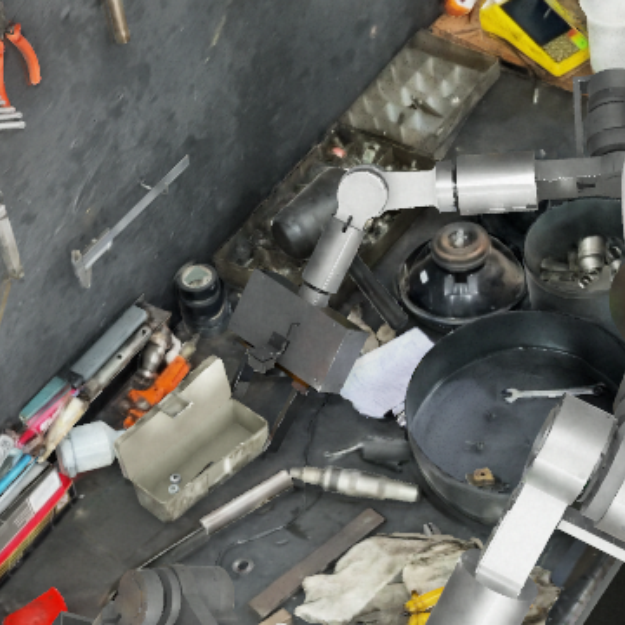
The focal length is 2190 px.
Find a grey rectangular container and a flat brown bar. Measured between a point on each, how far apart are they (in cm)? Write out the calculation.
Grey rectangular container: at (224, 422), depth ≈ 268.0 cm
Flat brown bar: at (356, 532), depth ≈ 254.3 cm
Gap across the image ≈ 20.3 cm
Depth gap = 268.0 - 254.3 = 13.7 cm
Straight-line distance = sqrt(gap across the image^2 + depth gap^2) = sqrt(20.3^2 + 13.7^2) = 24.5 cm
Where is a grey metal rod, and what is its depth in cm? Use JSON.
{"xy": [264, 490], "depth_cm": 258.4}
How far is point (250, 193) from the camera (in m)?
2.891
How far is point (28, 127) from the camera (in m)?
2.438
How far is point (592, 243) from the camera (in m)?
2.727
